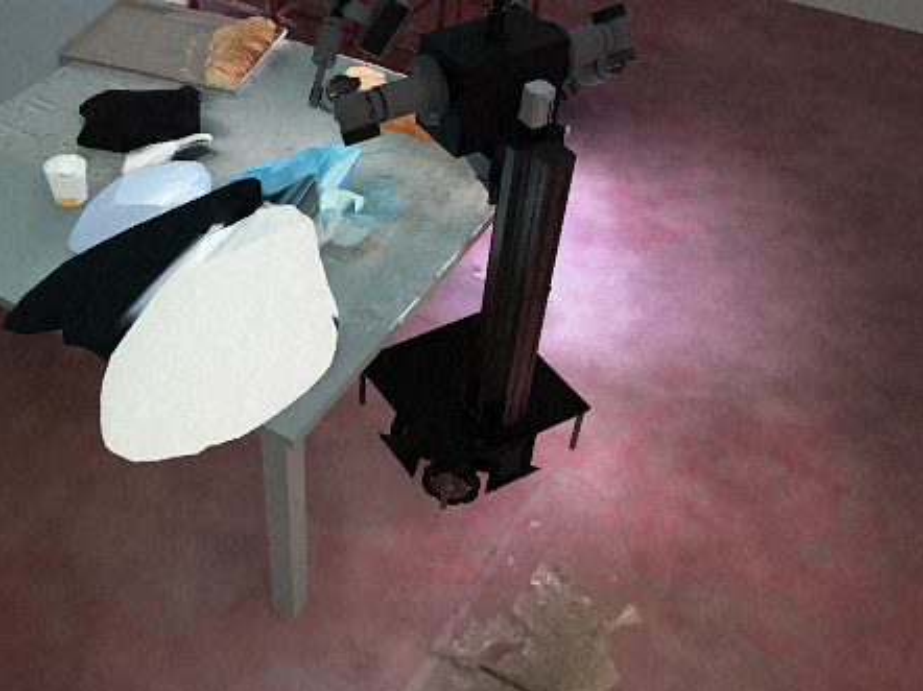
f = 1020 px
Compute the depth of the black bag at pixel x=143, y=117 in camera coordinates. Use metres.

About 2.88 meters.

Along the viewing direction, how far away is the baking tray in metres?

About 3.44 meters.

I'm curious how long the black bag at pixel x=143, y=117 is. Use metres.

About 0.33 meters.

